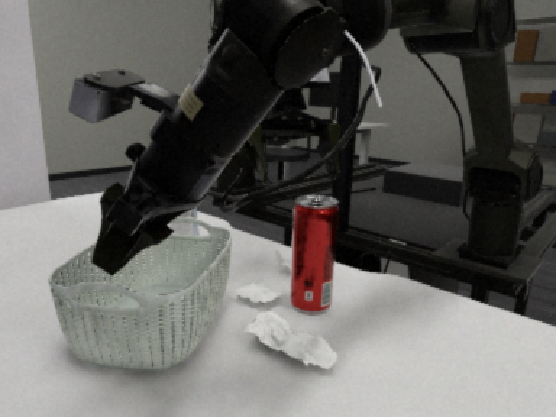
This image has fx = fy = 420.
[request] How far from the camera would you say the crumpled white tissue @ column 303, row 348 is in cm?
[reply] about 43.7cm
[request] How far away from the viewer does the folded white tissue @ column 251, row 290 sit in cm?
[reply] about 58.2cm
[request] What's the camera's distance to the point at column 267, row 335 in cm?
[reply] about 46.5cm
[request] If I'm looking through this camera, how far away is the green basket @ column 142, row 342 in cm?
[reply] about 40.2cm
